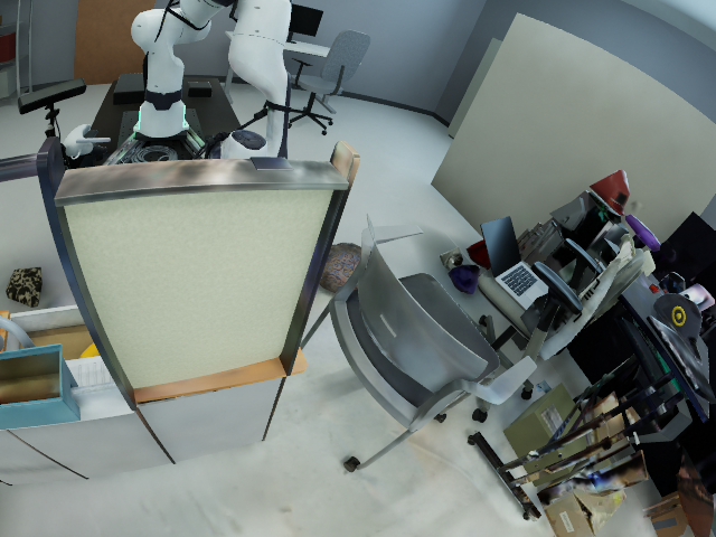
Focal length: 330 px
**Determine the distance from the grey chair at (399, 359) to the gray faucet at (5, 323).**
Approx. 0.845 metres.

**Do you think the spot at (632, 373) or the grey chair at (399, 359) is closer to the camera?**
The grey chair at (399, 359).

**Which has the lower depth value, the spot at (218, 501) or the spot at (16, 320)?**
The spot at (16, 320).

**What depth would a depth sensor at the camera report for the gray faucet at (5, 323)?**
Approx. 0.305 metres.

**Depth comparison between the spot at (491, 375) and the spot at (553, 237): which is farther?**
The spot at (553, 237).

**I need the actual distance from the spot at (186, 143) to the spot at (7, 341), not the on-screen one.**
Approx. 0.775 metres.

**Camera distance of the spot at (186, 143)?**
Approx. 0.906 metres.

